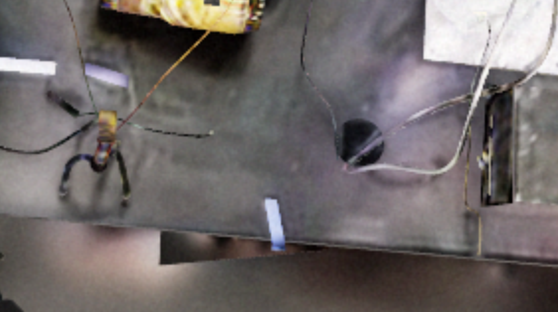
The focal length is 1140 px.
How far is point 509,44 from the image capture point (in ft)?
7.743

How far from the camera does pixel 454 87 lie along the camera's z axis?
2337mm

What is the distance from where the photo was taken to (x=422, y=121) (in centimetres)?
231.4

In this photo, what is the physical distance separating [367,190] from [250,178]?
23.4cm

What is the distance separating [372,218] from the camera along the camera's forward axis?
226.0cm

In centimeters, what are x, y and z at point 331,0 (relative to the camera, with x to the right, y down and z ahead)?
(10.8, -32.0, 233.9)

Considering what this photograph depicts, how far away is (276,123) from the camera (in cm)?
227.2

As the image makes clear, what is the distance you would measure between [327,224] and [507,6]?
1.878 ft

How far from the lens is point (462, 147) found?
227.2cm

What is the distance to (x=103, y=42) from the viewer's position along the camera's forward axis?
7.410 ft

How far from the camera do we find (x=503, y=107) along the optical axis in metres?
2.342

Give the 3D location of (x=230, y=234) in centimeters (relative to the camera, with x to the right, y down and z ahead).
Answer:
(-9.3, 15.0, 221.7)

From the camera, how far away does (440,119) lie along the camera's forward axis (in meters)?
2.320

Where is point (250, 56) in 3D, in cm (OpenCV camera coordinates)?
(-5.8, -20.1, 229.3)

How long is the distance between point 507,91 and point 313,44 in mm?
416

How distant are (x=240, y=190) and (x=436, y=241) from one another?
402mm

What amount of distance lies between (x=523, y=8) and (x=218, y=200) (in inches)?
28.89

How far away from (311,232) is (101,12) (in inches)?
23.64
